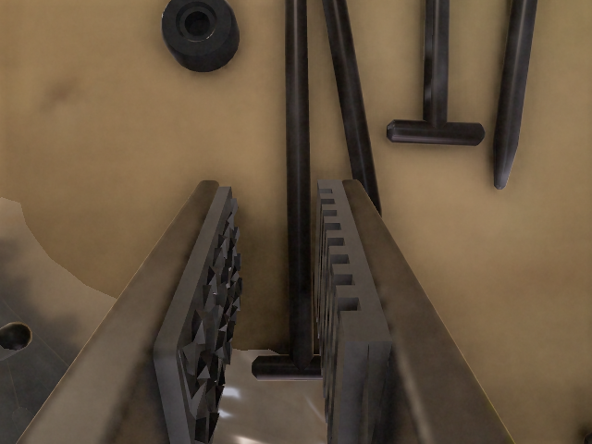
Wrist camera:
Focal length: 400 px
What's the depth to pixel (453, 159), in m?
approx. 0.085 meters
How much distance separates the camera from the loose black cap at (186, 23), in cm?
approx. 8.2 centimeters
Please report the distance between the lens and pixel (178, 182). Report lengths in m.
approx. 0.086 meters
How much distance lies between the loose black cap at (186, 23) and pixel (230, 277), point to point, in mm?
approx. 53 millimeters
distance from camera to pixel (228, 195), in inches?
approx. 2.6 inches
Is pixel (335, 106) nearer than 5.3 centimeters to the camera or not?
no
